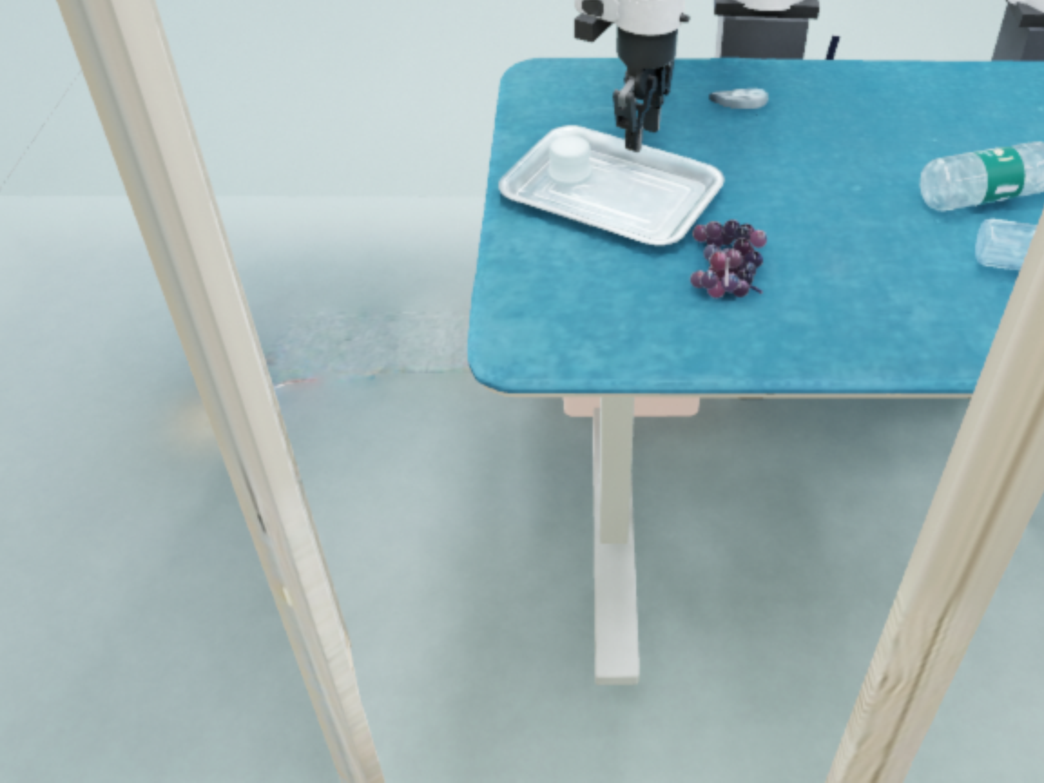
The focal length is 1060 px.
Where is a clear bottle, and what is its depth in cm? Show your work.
Location: (1039, 158)
Edges: (988, 149), (998, 201)
Size in the image = √((998 − 988)² + (201 − 149)²) = 53 px
Physical size ≈ 6.7 cm
Depth = focal length × physical size / size in the image = 1060 × 6.7 / 53 = 134.0 cm
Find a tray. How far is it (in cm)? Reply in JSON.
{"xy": [647, 211], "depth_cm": 134.9}
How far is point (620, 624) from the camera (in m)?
1.733
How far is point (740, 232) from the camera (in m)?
1.261
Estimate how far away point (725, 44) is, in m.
1.775
